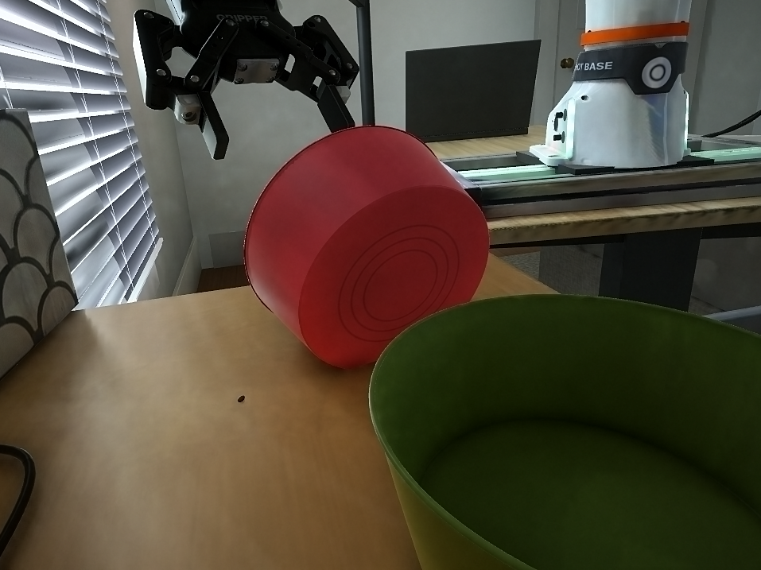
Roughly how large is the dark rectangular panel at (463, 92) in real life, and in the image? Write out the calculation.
True size ≈ 35.8 cm
Edge pixels: (405, 97), (534, 86)
Size in pixels = √((534 − 405)² + (97 − 86)²) = 129 px
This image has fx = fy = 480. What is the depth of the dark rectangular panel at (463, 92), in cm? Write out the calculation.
Depth = focal length × true size / size in pixels = 480 × 35.8 / 129 = 133.2 cm
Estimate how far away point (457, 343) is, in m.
0.174
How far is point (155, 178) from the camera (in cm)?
175.7
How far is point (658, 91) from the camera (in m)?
0.559
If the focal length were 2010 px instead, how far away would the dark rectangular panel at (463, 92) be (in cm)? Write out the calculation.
Depth = focal length × true size / size in pixels = 2010 × 35.8 / 129 = 557.8 cm
